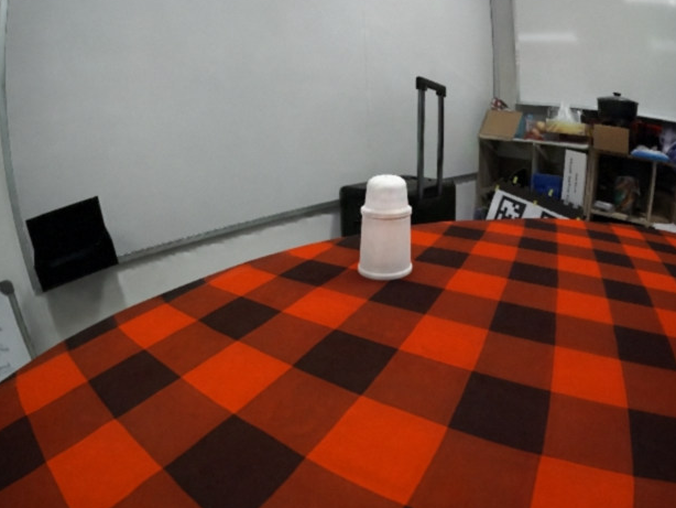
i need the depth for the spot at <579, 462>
9.9 cm.

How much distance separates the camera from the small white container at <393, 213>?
25.0 cm.

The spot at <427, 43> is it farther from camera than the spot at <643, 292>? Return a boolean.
True

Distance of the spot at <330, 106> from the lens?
122.4 cm.

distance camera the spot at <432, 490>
10.1 cm.

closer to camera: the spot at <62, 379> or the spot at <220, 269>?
The spot at <62, 379>.

